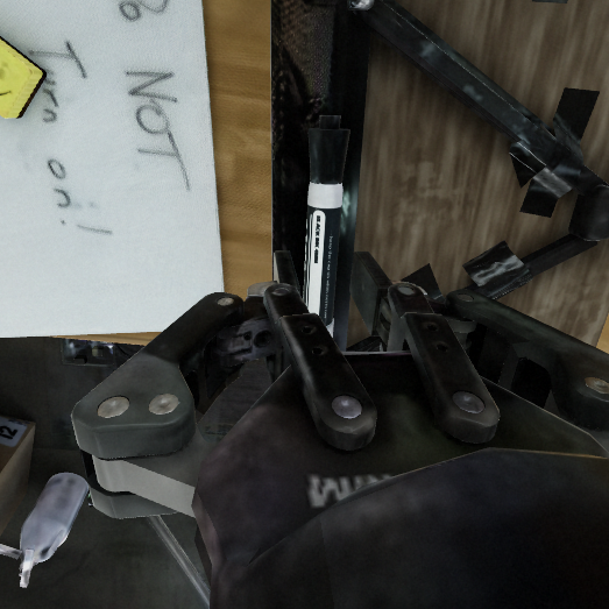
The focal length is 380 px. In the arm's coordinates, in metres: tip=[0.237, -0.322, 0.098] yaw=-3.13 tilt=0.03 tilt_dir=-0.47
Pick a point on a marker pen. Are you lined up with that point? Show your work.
Marker pen: at (318, 297)
Spot straight below the gripper: (317, 262)
Error right in the image ≈ 0.002 m
Error up in the image ≈ -0.020 m
Image right, in the arm's axes = (cos(yaw), sin(yaw)) = (cos(-3.13), sin(-3.13)) = (-1.000, -0.012)
Image up, in the arm's axes = (-sin(yaw), cos(yaw)) = (0.012, -1.000)
Move = error right × image right + error up × image up = 0.002 × (-1.000, -0.012) + (-0.020) × (0.012, -1.000) = (-0.002, 0.020) m
New position = tip + move = (0.237, -0.322) + (-0.002, 0.020) = (0.235, -0.302) m
Length of the move = √((-0.002)² + 0.020²) = 0.02010 m
Lined up (within 0.02 m)? 0.02010 ≥ 0.02, so no
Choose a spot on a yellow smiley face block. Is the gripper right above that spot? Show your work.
Yellow smiley face block: at (6, 76)
Spot straight below the gripper: (317, 262)
Error right in the image ≈ -0.240 m
Error up in the image ≈ 0.086 m
Image right, in the arm's axes = (cos(yaw), sin(yaw)) = (cos(-3.13), sin(-3.13)) = (-1.000, -0.012)
Image up, in the arm's axes = (-sin(yaw), cos(yaw)) = (0.012, -1.000)
Move = error right × image right + error up × image up = -0.240 × (-1.000, -0.012) + 0.086 × (0.012, -1.000) = (0.241, -0.083) m
New position = tip + move = (0.237, -0.322) + (0.241, -0.083) = (0.478, -0.405) m
Length of the move = √(0.241² + (-0.083)²) = 0.255 m
Lined up (within 0.02 m)? 0.255 ≥ 0.02, so no
